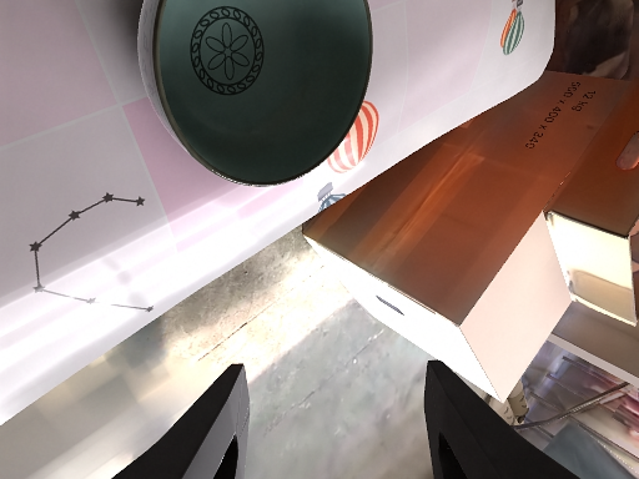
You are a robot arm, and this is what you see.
In its own camera frame, must the tool tip rise or drop to point straight at the spot at pixel (29, 21)? -> Up.
How far left or right should I steer the arm to line up with the spot at pixel (112, 215), in millimeters? -> Left: 107 mm.
How far are the pincers' tips from the spot at pixel (91, 349), in millimeters? -> 222 mm.
To get my fingers lined up with the spot at pixel (29, 21), which way and how far do I move sideways, in millimeters? -> Left: 119 mm.
how far forward must the claw go to be level with the spot at pixel (29, 21)
Give it in millimeters. -> 126 mm.
